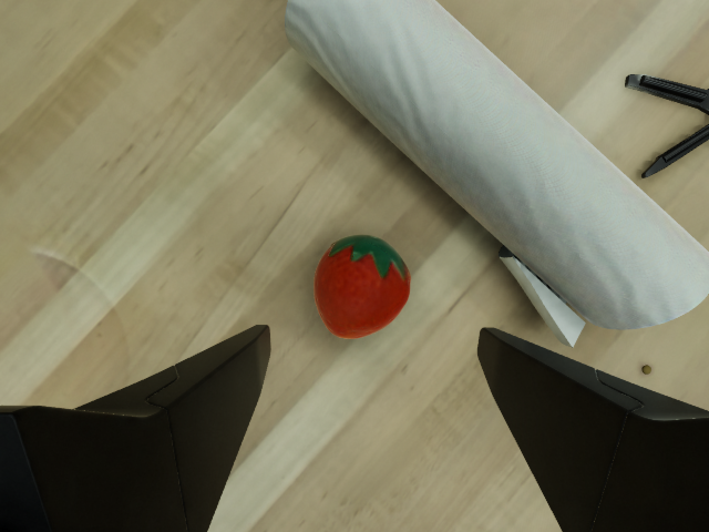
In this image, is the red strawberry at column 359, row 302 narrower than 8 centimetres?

Yep

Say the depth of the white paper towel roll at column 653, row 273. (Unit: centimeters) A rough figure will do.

12 centimetres

